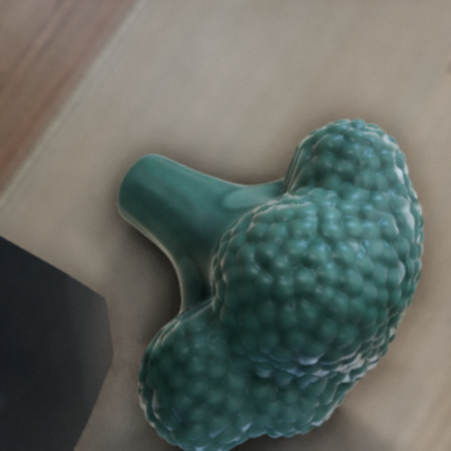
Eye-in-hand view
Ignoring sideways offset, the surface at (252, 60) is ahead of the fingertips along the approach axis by 0.038 metres.
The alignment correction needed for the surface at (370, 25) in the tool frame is 0.016 metres right and 0.043 metres up.
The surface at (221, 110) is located 0.045 metres from the end effector's fingertips.
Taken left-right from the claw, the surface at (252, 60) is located 0.007 metres left.
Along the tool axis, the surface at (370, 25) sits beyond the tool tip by 0.042 metres.
